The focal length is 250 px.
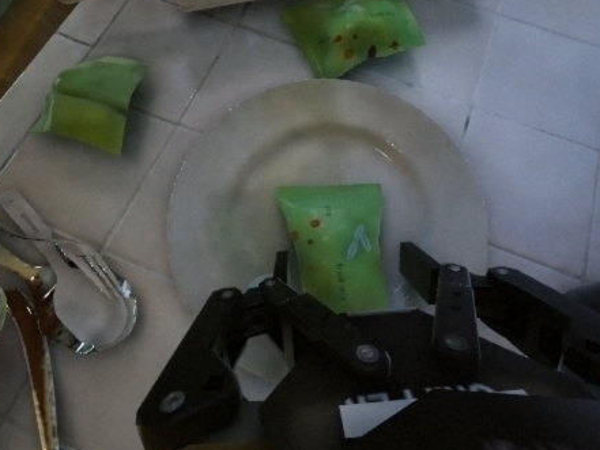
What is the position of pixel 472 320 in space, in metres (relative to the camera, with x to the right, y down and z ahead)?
(0.053, 0.029, 0.076)

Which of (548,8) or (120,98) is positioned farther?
(548,8)

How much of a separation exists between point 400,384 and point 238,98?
224mm

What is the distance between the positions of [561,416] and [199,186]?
0.182 m

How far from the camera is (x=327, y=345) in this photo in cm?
7.4

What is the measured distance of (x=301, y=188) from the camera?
0.183 meters

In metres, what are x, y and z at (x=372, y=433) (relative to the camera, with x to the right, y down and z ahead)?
(0.011, 0.032, 0.039)

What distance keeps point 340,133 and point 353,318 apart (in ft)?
0.478

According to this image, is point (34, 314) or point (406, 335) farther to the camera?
point (34, 314)

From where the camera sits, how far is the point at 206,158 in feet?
0.580

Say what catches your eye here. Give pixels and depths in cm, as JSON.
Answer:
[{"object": "metal utensil", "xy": [40, 367], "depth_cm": 16.6}, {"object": "green packet", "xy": [100, 101], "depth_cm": 18.7}]

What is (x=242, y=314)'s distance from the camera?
0.108 metres

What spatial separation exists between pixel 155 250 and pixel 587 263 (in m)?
0.321

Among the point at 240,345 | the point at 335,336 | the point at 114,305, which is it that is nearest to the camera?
the point at 335,336

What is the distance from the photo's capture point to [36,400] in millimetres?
161

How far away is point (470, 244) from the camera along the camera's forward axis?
16.3 centimetres

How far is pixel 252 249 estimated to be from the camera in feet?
0.581

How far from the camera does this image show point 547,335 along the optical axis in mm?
92
